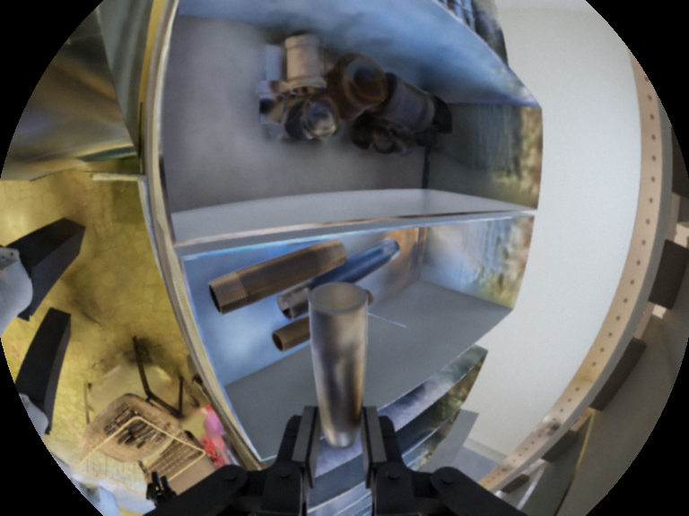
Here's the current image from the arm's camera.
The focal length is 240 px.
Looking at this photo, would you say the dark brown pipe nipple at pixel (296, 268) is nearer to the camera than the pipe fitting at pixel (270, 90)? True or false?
False.
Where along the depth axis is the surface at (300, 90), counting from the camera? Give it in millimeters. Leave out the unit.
138
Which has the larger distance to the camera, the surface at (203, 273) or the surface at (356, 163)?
surface at (356, 163)
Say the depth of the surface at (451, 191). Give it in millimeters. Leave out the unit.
290
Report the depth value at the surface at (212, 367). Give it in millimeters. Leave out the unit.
73
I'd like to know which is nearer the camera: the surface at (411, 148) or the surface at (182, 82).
surface at (182, 82)
